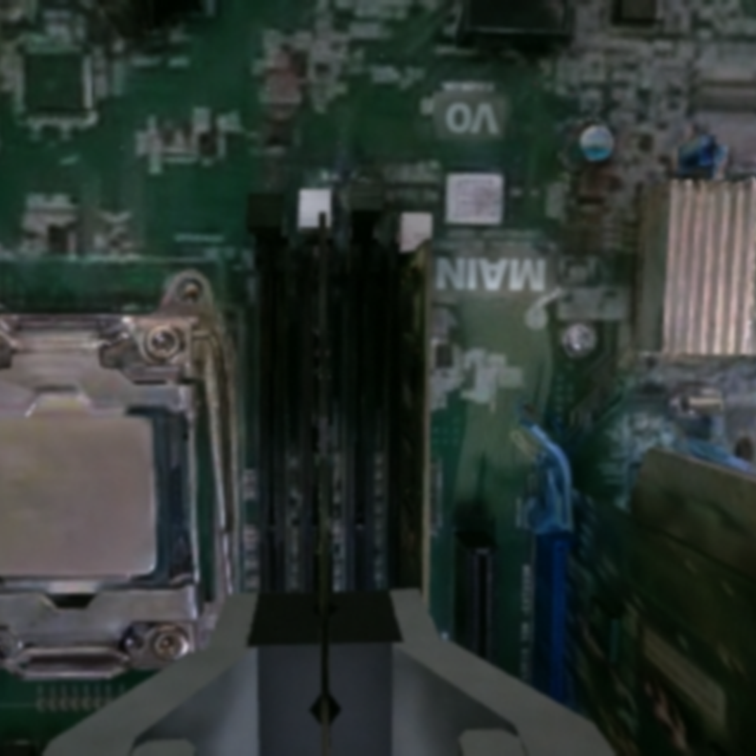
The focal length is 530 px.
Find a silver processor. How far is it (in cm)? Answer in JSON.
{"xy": [72, 483], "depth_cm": 12.0}
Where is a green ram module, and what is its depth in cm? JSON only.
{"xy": [416, 554], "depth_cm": 10.3}
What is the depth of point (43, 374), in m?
0.117
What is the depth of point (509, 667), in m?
0.134
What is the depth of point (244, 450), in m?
0.127
